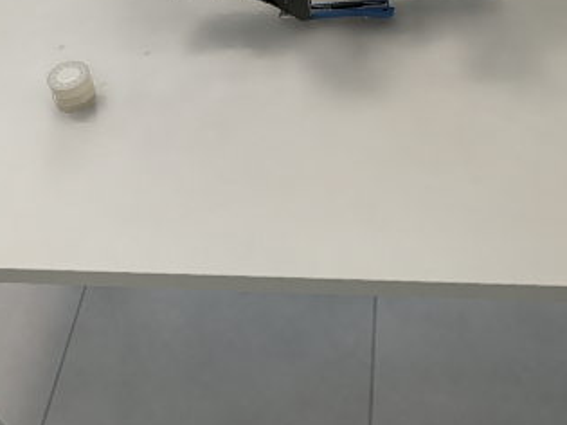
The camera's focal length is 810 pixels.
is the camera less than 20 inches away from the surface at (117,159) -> No.
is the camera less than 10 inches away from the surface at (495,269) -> No.
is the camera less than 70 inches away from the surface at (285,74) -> Yes.
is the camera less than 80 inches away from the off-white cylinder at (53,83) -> Yes.
